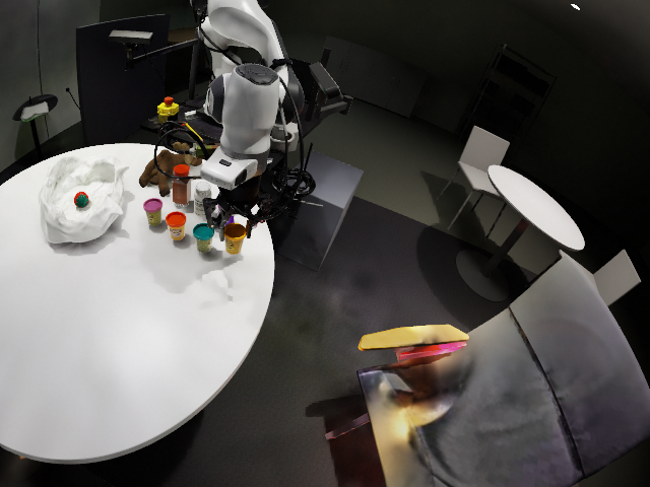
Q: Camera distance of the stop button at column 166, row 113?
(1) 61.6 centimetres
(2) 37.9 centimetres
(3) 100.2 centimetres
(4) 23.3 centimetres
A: (3)
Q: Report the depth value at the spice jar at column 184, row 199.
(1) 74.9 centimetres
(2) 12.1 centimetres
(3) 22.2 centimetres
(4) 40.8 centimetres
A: (1)
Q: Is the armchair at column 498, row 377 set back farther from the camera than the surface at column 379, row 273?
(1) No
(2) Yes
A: (1)
